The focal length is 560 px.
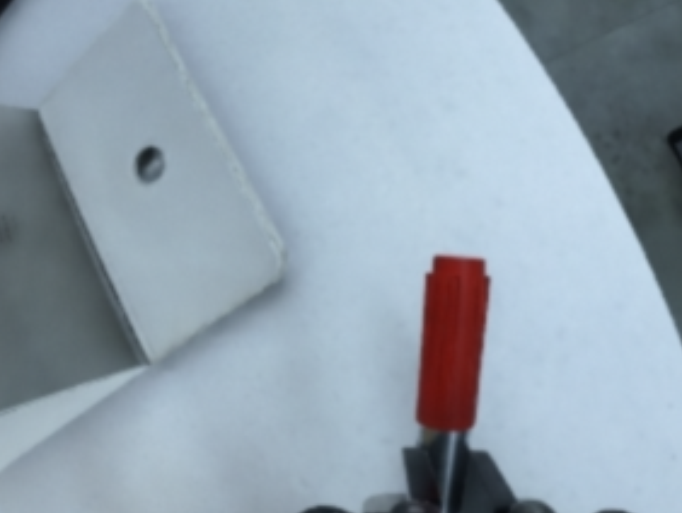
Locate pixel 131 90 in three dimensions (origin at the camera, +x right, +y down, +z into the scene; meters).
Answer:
(-0.109, -0.092, 0.279)

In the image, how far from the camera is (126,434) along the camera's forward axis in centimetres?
32.1

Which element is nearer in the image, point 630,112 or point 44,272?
point 44,272

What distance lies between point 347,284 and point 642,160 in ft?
3.016

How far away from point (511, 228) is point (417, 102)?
71 mm

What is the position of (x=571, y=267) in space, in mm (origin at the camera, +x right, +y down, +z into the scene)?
(99, 2, 228)

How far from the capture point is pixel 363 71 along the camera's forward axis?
0.260m

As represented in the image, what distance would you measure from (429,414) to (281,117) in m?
0.178

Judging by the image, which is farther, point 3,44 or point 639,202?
point 639,202

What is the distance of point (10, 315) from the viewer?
0.733 ft

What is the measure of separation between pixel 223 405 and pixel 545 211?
0.632 feet

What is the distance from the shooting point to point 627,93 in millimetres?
964

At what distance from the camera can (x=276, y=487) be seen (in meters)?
0.283

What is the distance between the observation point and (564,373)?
0.229m

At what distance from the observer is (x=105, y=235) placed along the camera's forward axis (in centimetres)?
29.0

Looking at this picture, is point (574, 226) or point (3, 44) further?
point (3, 44)

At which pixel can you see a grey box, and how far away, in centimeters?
[170,274], 27.4 centimeters

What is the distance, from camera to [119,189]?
0.285 metres
